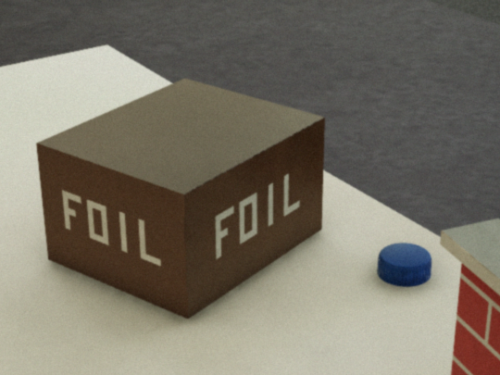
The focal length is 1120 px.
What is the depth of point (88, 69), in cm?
95.0
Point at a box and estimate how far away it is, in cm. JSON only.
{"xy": [153, 204], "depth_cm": 58.5}
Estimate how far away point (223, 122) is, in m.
0.651
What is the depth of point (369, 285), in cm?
63.7
